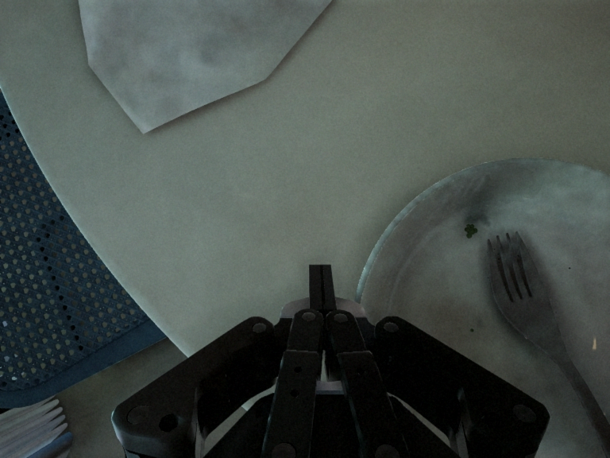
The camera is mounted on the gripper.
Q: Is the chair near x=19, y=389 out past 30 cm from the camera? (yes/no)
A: yes
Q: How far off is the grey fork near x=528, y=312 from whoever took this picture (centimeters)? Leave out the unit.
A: 20.7
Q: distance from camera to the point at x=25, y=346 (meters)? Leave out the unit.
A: 0.517
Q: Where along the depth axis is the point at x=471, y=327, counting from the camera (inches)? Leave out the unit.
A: 8.5
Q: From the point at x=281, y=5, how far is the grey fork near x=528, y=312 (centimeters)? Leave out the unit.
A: 23.7
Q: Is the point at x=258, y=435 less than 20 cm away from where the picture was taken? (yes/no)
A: yes
